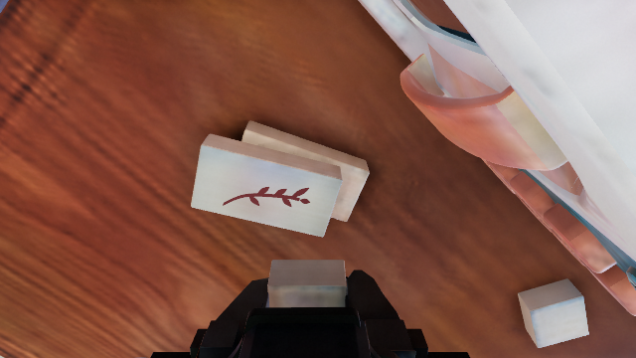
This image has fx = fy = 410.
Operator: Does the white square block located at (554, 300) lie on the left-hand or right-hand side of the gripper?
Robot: right
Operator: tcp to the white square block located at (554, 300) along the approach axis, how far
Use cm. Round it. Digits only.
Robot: 5
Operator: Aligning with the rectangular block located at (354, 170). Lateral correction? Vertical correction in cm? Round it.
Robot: 2 right, 4 up
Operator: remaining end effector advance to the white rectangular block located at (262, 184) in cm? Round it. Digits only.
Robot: 2
